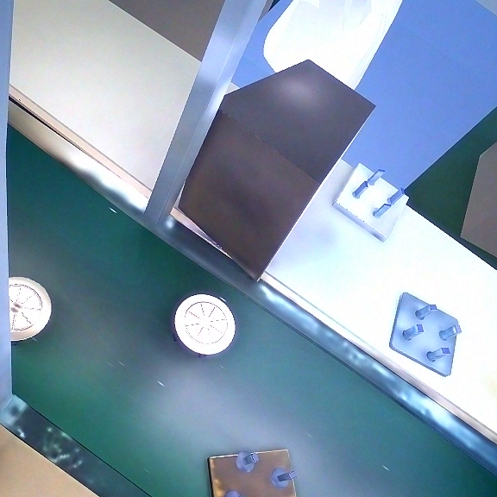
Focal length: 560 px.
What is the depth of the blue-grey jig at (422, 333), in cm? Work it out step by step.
True size ≈ 13.9 cm
Opposite edges: (394, 321), (454, 347)
Apparent size = √((454 - 394)² + (347 - 321)²) = 65 px
Depth = focal length · true size / apparent size = 560 · 13.9 / 65 = 119.8 cm
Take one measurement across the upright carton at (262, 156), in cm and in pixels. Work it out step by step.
True size ≈ 36.9 cm
Opposite edges: (208, 236), (322, 68)
Apparent size = √((322 - 208)² + (236 - 68)²) = 203 px
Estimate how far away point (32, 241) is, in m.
1.002
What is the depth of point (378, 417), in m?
1.040
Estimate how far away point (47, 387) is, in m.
0.895
